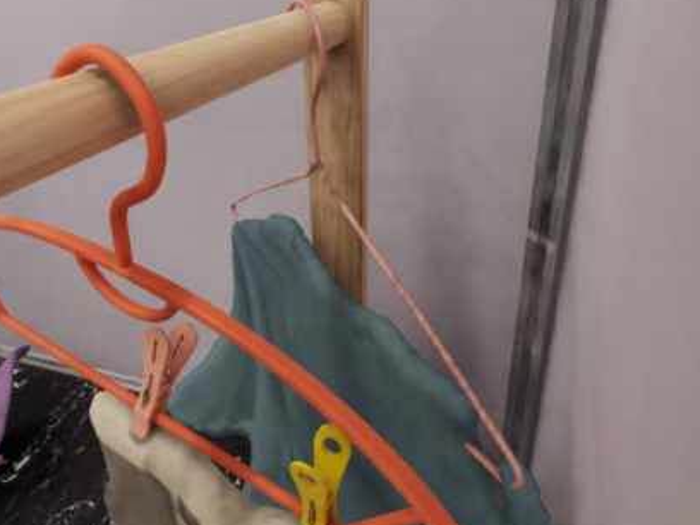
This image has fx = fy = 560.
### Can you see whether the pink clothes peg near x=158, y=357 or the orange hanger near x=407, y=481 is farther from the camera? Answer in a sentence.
The farther one is the pink clothes peg.

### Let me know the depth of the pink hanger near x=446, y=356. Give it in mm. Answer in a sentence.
I'd say 303 millimetres.

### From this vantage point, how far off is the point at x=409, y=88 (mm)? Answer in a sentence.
I'd estimate 634 millimetres.

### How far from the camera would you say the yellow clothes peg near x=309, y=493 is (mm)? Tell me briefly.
234 millimetres, roughly.

